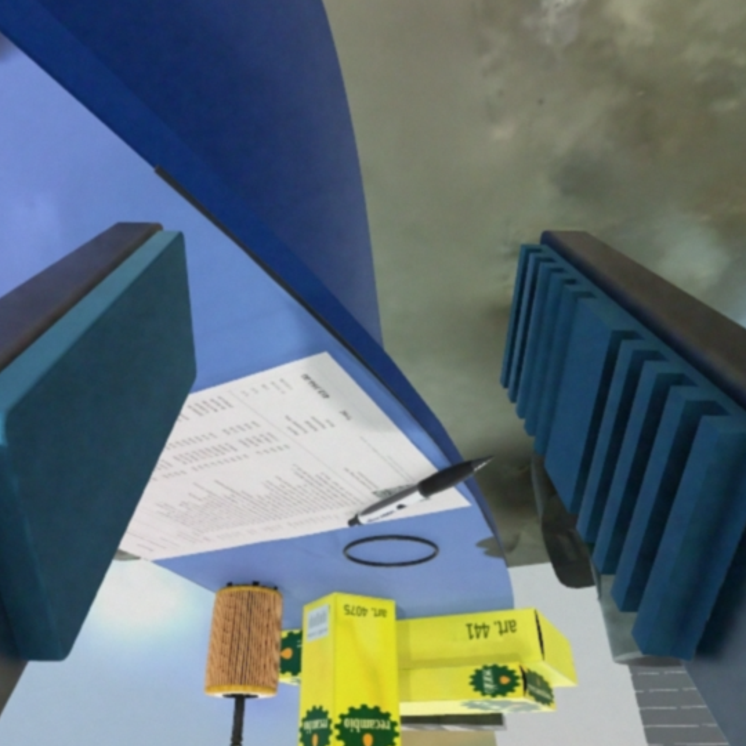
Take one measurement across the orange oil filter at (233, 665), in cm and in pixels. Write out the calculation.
Physical size: about 6.5 cm
Edges: (207, 663), (278, 670)
Size in the image = sqrt((278 - 207)^2 + (670 - 663)^2) = 71 px
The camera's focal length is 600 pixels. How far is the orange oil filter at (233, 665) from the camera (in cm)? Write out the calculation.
Depth = focal length * physical size / size in the image = 600 * 6.5 / 71 = 54.9 cm
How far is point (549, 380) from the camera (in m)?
0.066
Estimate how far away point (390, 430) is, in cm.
31.3
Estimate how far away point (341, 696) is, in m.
0.553
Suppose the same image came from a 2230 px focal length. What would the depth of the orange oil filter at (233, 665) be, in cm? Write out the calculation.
Depth = focal length * physical size / size in the image = 2230 * 6.5 / 71 = 204.2 cm
